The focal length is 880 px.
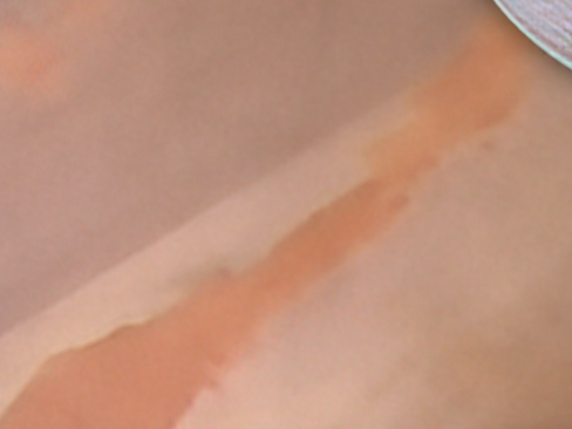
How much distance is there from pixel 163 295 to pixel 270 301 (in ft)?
0.103

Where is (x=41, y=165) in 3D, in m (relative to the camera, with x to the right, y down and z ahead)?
(-0.075, -0.015, 0.272)

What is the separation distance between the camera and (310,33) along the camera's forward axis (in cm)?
28.4

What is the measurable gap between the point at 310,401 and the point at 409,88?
10.2 cm

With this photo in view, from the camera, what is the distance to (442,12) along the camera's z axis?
0.935 ft

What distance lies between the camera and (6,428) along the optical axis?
247mm

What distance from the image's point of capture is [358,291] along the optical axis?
0.844 ft

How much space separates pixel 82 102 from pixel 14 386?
3.53 inches

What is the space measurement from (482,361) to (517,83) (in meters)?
0.088

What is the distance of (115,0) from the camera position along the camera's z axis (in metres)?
0.289

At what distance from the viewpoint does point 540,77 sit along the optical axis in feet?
0.909

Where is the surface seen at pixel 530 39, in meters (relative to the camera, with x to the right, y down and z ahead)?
(0.077, -0.055, 0.281)

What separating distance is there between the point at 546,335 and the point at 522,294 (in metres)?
0.014

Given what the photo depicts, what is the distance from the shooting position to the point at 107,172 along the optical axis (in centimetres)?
27.0

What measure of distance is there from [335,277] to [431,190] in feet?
0.130

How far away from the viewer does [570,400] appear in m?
0.247

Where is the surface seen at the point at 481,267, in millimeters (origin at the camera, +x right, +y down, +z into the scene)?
(57, 16, 259)

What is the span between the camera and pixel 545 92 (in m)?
0.275
